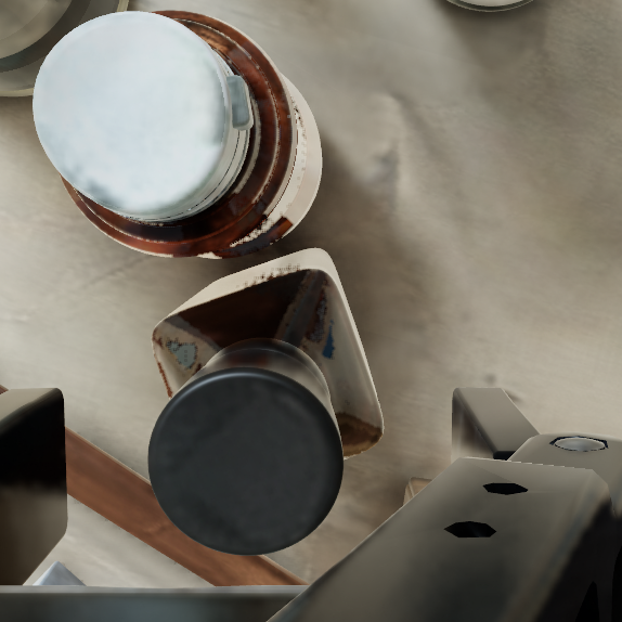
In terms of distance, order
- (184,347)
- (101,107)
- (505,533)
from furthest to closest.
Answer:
(184,347), (101,107), (505,533)

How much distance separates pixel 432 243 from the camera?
11.07 inches

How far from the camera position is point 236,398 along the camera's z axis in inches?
5.29

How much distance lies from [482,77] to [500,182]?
0.030 metres

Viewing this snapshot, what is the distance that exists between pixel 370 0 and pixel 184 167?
0.159 meters

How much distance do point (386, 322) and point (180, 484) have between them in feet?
0.508

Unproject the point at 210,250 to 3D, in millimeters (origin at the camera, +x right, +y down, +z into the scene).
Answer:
(-18, -11, 174)

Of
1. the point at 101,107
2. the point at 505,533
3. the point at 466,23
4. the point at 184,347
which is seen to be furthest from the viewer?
the point at 466,23

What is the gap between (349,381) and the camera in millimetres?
184

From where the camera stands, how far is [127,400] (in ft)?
0.942

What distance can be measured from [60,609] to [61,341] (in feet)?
0.754

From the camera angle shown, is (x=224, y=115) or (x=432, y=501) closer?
(x=432, y=501)

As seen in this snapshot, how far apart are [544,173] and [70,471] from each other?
16.0 centimetres

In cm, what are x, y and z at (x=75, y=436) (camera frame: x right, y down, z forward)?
(-6.7, 3.5, 27.7)

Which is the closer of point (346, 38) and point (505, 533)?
point (505, 533)

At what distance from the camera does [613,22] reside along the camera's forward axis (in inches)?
10.77

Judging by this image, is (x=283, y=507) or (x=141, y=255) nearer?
(x=283, y=507)

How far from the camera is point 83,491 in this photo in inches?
10.91

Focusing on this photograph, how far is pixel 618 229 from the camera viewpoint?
0.919 ft

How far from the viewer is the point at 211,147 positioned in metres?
0.134

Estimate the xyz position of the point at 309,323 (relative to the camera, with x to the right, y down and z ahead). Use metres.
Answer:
(0.000, 0.002, 0.180)

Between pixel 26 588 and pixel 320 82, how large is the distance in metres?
0.226

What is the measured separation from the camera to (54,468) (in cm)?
13.4
